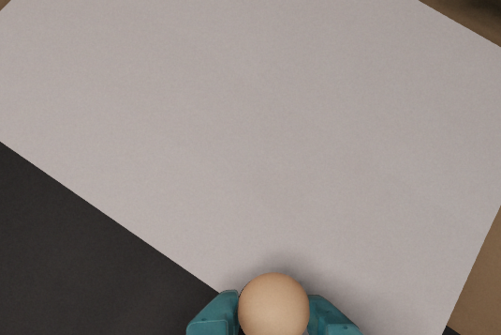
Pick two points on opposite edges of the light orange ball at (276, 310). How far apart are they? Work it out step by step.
Physical size ≈ 2.4 cm
Edges: (237, 310), (308, 310)
Size in pixels = 308 − 237 = 71 px
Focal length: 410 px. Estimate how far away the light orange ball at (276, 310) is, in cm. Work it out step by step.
Depth = focal length × physical size ÷ size in pixels = 410 × 2.4 ÷ 71 = 13.9 cm
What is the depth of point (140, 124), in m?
0.22
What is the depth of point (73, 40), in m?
0.23
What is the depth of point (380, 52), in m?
0.24
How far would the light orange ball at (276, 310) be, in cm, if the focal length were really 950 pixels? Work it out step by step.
Depth = focal length × physical size ÷ size in pixels = 950 × 2.4 ÷ 71 = 32.1 cm
